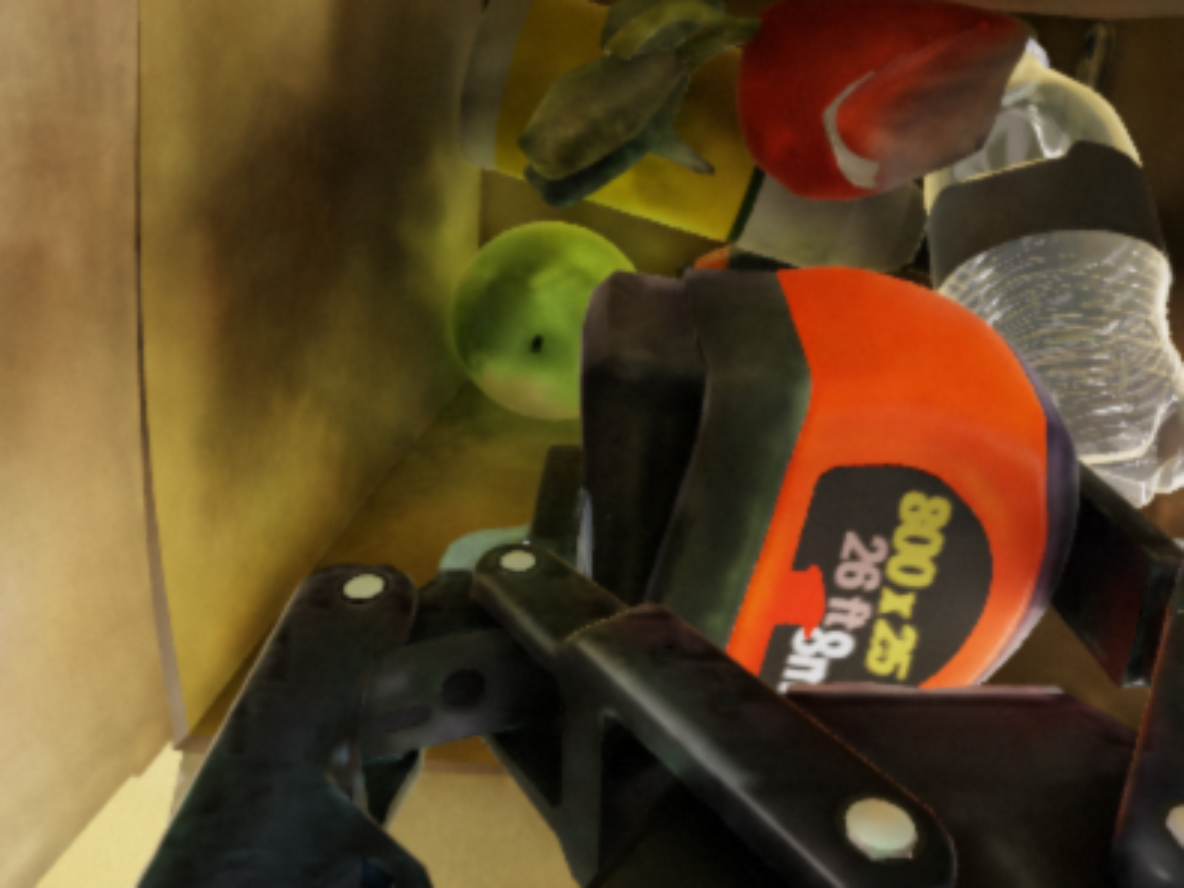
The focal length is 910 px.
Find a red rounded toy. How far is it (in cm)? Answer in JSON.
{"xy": [802, 76], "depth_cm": 24.3}
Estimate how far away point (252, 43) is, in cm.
17.6
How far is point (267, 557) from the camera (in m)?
0.224
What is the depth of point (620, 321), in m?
0.138
